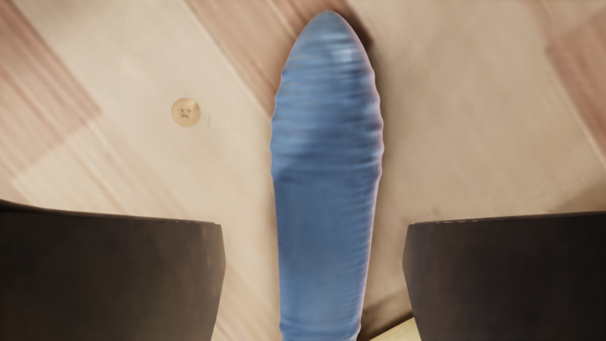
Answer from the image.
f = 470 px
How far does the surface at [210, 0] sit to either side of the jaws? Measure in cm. 2.3 cm left or so.
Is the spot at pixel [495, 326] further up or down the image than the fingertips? In the image, the spot at pixel [495, 326] appears further down.
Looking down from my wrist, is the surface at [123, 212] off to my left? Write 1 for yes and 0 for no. 1
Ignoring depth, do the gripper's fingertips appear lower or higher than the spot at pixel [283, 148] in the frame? The gripper's fingertips are lower in the frame.
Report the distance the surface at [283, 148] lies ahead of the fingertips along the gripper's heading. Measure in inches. Approx. 0.5 in.
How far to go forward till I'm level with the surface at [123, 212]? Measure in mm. About 19 mm along the axis.
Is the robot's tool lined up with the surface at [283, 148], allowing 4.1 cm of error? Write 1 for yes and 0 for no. 1
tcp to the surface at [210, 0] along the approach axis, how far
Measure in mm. About 37 mm along the axis.
